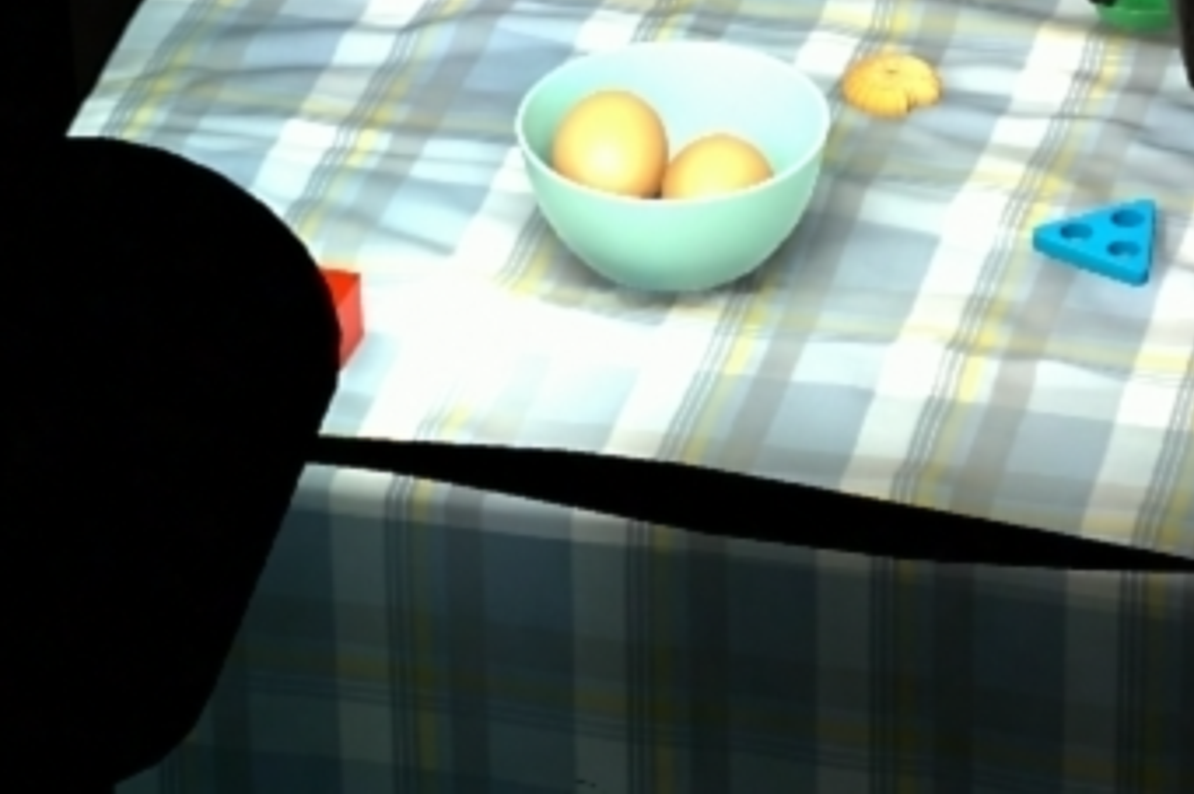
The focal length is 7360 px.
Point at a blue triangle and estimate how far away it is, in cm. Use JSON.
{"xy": [1115, 225], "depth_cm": 282.3}
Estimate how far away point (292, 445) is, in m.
1.99
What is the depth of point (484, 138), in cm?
288.1
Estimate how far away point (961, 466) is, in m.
2.69
